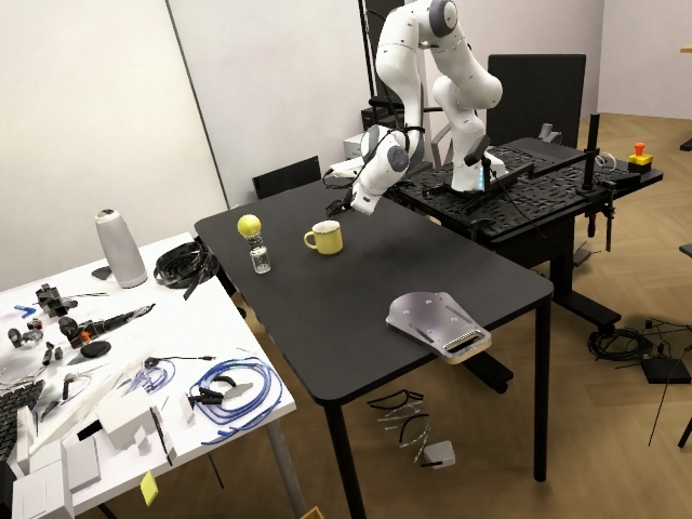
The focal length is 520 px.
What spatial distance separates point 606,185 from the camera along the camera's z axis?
1752mm

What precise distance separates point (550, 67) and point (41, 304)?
253.1cm

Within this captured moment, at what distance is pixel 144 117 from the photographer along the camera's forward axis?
2572 mm

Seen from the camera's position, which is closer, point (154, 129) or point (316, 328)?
point (316, 328)

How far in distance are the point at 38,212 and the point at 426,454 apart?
79.99 inches

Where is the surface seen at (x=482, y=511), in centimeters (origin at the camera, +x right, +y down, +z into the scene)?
(42.7, 78.9, 161.3)

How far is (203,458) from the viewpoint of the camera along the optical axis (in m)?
1.99

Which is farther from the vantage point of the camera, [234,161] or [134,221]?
[234,161]

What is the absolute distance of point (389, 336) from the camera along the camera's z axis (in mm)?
1260

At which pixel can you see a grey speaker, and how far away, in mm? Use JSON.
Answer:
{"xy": [127, 253], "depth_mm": 1715}

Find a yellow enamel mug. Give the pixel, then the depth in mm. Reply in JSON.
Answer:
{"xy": [325, 237], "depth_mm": 1651}

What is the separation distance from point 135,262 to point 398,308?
3.118 ft

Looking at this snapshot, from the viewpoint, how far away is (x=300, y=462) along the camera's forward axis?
1899mm

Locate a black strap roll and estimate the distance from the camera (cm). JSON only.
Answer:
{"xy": [178, 265], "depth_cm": 180.8}

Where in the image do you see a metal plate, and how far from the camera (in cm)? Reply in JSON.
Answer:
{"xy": [428, 330], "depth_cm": 122.8}

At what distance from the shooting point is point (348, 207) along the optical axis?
155.4 centimetres

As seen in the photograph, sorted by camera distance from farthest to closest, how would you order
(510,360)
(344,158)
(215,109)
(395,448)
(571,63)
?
(344,158) > (215,109) > (571,63) > (510,360) > (395,448)

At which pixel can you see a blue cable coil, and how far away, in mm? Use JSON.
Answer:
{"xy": [254, 401], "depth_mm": 1162}

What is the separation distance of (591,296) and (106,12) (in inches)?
102.98

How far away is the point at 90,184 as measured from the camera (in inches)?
98.84

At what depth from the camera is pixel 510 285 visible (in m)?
1.36

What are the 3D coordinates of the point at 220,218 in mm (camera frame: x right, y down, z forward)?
(-520, -168, 2134)
